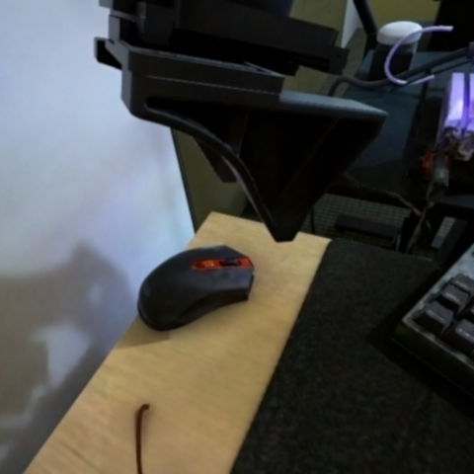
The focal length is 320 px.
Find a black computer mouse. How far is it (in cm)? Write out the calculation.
Location: (224, 272)
Opposite edges: (137, 307), (250, 261)
Apparent size = √((250 - 137)² + (307 - 261)²) = 122 px
True size ≈ 11.5 cm
Distance = focal length · true size / apparent size = 320 · 11.5 / 122 = 30.2 cm
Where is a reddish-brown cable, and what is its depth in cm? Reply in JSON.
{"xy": [145, 406], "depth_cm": 23.8}
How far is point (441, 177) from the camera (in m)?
0.353
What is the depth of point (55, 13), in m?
0.495
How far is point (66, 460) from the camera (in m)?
0.226
